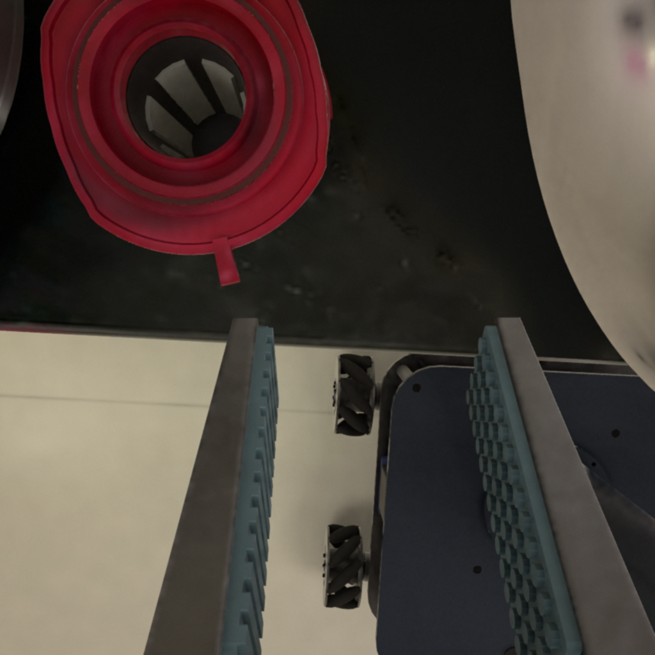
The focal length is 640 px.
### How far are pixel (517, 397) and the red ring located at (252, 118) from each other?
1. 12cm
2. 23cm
1. 12cm

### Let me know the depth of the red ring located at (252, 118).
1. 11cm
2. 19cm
2. 19cm

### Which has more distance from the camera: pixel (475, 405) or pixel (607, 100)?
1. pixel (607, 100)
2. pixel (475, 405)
1. pixel (607, 100)

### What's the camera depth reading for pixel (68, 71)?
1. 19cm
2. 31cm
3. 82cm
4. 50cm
1. 19cm

